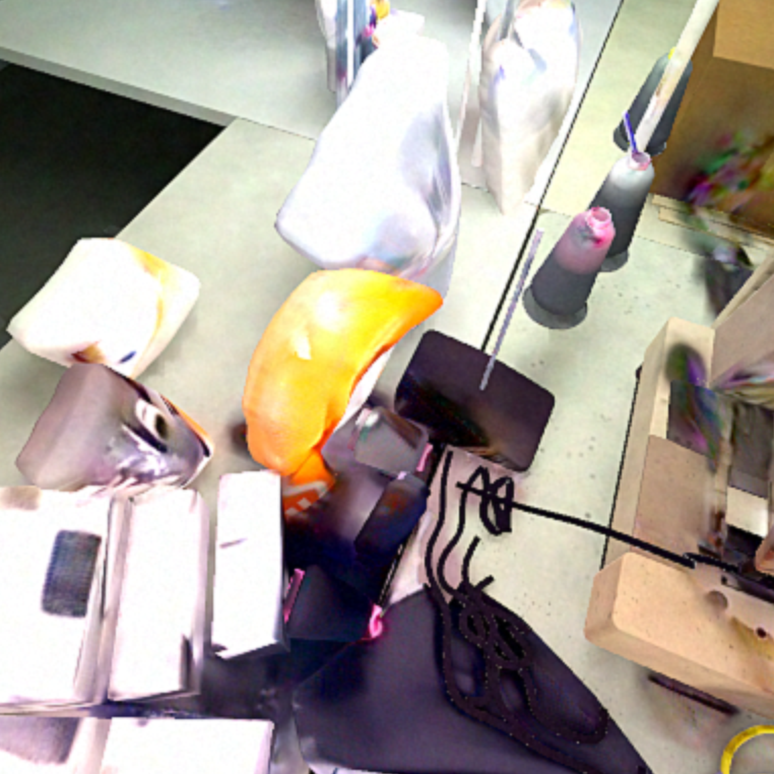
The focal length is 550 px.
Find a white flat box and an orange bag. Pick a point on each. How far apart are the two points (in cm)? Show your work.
White flat box: at (49, 766), depth ≈ 49.6 cm
Orange bag: at (336, 370), depth ≈ 61.7 cm
Offset in the image plane ≈ 44.0 cm
Depth offset = 61.7 - 49.6 = 12.1 cm
Distance = sqrt(offset in the image plane^2 + depth offset^2) = sqrt(44.0^2 + 12.1^2) = 45.6 cm
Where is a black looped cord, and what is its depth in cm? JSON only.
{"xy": [480, 610], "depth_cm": 66.0}
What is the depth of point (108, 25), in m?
1.423
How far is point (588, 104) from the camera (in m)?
1.318
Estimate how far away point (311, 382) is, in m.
0.616
